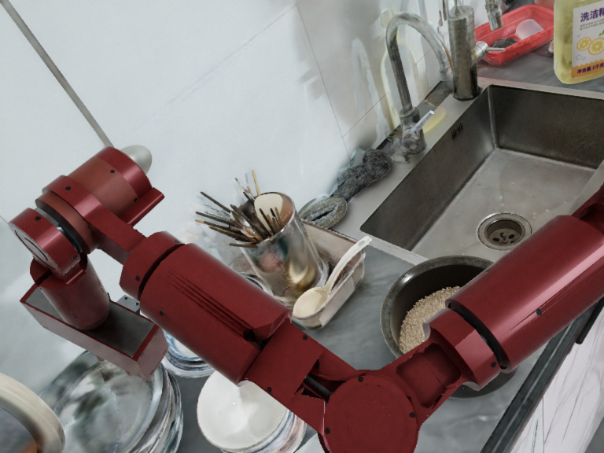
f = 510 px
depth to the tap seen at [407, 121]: 108.9 centimetres
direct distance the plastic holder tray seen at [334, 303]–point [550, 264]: 52.5 centimetres
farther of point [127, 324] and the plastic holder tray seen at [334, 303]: the plastic holder tray seen at [334, 303]
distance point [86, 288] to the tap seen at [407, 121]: 81.5 centimetres
